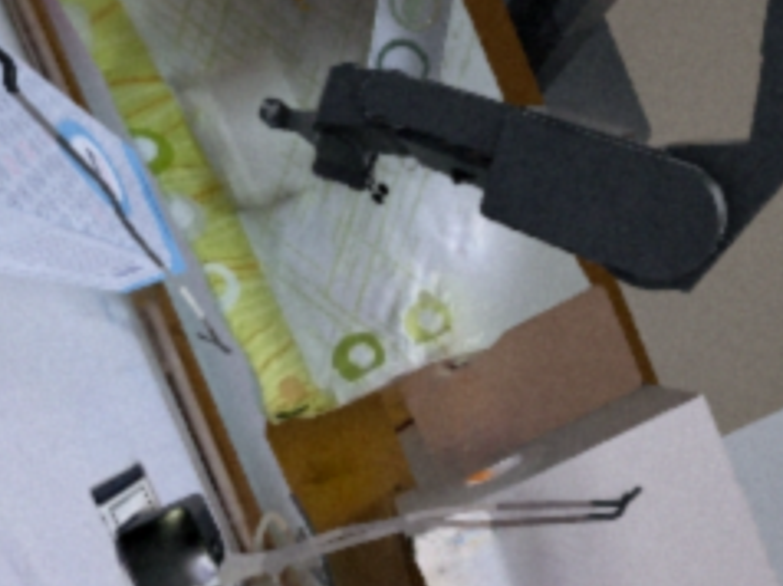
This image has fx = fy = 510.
The brown cardboard sheet near <458, 413> is approximately 141 millimeters in width.
The overall length of the brown cardboard sheet near <458, 413> works out to 352 millimeters.
In the depth comparison of the brown cardboard sheet near <458, 413> and the black power adapter near <166, 564>, the closer one is the black power adapter.
As far as I can tell, the white cardboard box near <435, 34> is 716 millimeters from the camera.
